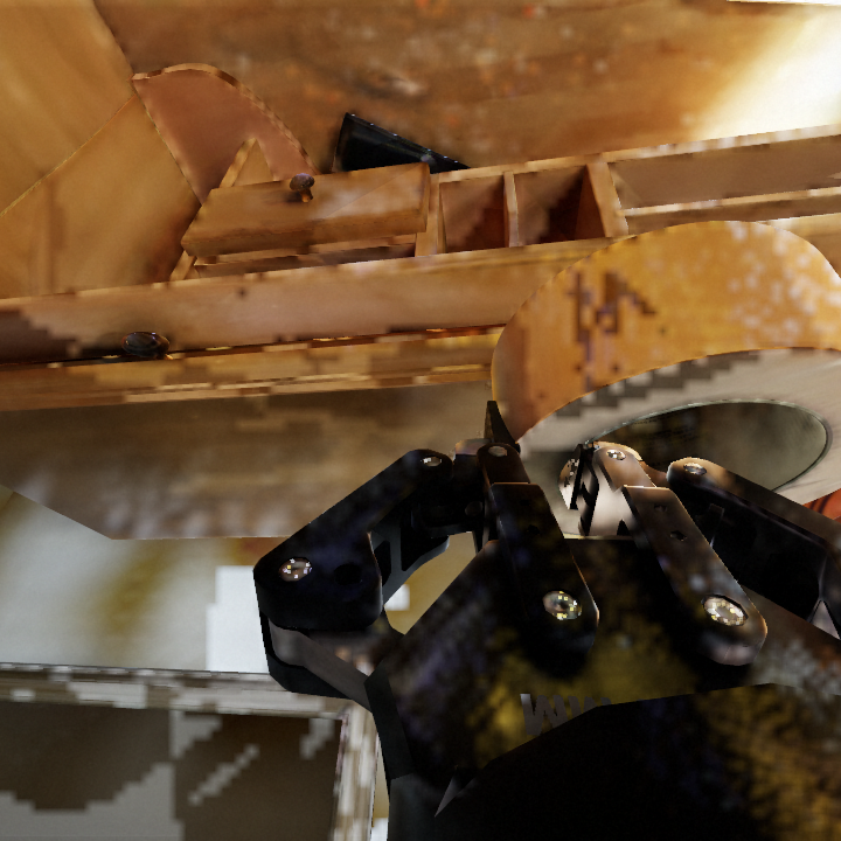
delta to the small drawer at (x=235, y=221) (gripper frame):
left 21.0 centimeters, up 6.2 centimeters and forward 27.3 centimeters
